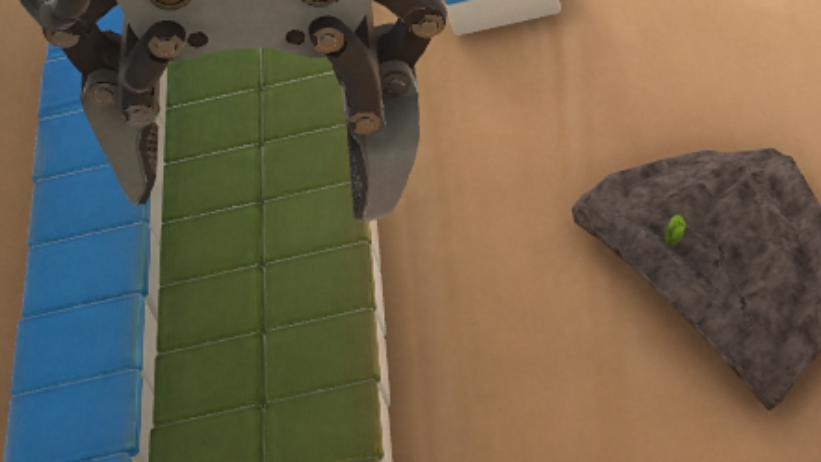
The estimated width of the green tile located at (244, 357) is 4 centimeters.
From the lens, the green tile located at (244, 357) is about 58 centimeters away.
